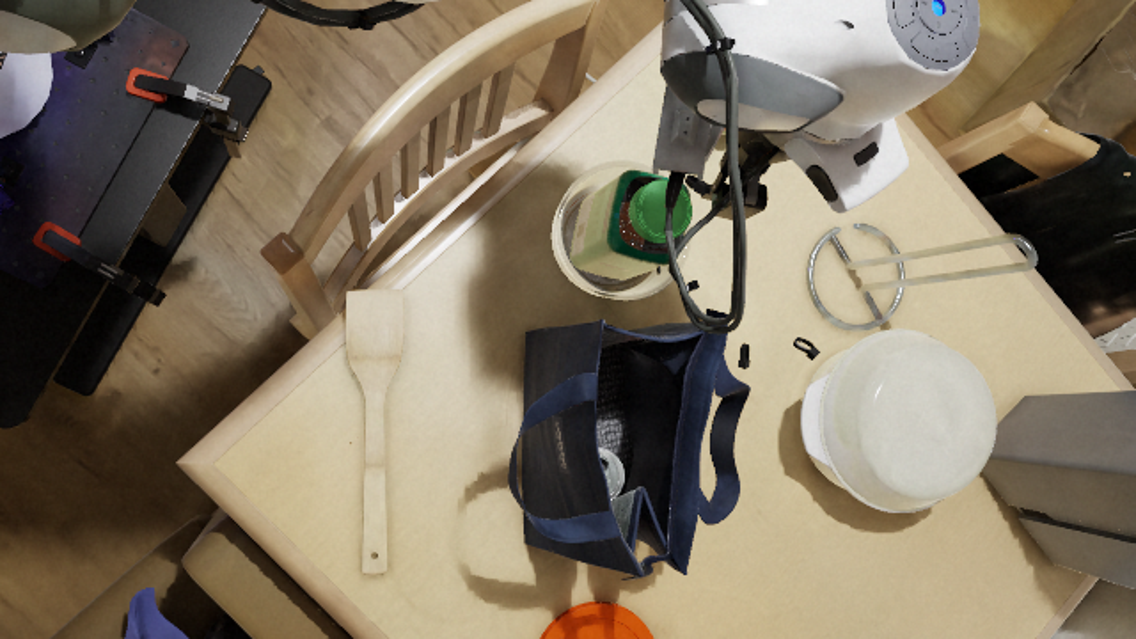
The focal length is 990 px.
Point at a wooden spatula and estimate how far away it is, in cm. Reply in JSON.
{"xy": [378, 366], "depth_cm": 105.5}
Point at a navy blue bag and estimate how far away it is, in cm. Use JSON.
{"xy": [611, 400], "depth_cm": 112.2}
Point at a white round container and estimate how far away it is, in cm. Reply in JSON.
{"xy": [927, 426], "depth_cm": 105.9}
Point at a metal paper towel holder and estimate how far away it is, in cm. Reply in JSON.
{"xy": [986, 242], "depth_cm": 95.5}
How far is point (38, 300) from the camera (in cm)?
101.8
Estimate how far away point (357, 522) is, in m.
1.049
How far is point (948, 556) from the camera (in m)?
1.222
